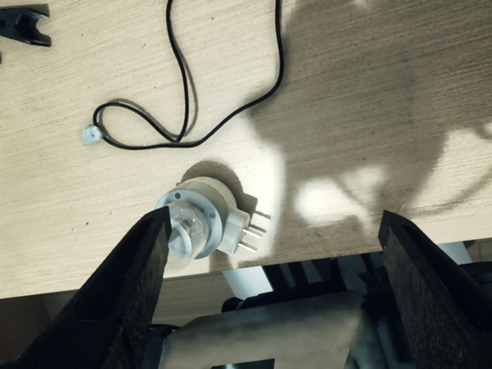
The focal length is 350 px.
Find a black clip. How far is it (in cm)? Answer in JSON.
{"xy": [13, 27], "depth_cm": 28.6}
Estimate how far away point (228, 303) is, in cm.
47.2
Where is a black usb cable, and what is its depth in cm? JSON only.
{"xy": [93, 134], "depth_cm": 30.6}
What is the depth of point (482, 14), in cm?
22.7
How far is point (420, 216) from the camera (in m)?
0.266
